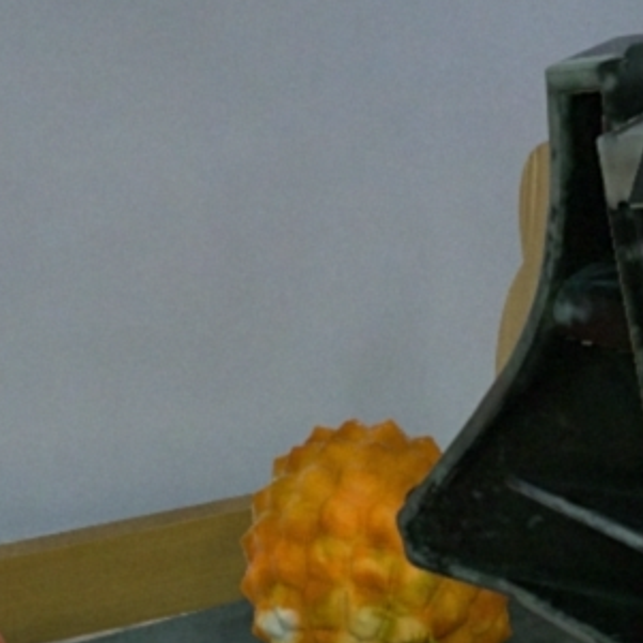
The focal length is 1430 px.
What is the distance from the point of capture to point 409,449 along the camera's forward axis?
0.511 meters

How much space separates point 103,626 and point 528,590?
375 millimetres

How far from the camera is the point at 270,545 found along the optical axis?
497 millimetres

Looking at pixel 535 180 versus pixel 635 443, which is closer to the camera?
pixel 635 443

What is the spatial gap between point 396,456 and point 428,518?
0.224m

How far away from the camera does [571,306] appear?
216 mm

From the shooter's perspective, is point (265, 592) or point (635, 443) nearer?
point (635, 443)

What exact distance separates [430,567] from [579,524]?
0.131 feet

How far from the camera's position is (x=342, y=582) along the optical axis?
474 millimetres

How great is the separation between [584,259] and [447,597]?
275 millimetres

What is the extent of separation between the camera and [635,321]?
203 mm

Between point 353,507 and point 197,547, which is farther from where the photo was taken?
point 197,547

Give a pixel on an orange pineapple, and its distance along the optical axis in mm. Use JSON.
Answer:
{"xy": [349, 488], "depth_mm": 489}

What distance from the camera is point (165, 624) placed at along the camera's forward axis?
1.876 ft

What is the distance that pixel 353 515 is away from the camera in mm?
482

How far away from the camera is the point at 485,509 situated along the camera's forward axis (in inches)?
10.48

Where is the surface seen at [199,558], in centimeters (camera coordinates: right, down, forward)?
(-5.1, 10.0, 59.7)

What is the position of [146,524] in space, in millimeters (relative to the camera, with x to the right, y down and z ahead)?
(-72, 83, 584)
